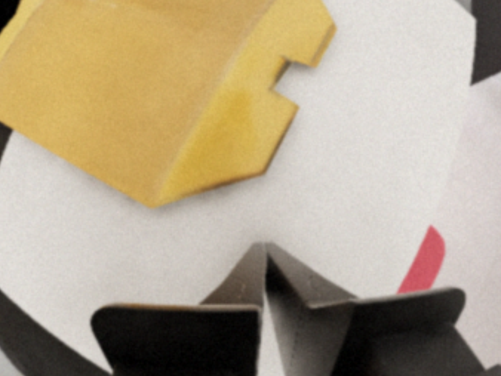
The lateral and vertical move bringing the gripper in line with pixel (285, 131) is 0.4 inches to the right and 2.0 inches up.
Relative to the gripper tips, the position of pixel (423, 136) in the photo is higher.
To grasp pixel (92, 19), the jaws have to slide left.
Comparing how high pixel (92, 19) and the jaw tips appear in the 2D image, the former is higher.
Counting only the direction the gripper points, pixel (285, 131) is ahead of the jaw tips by 1.0 inches.
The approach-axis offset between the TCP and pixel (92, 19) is 2.1 inches.
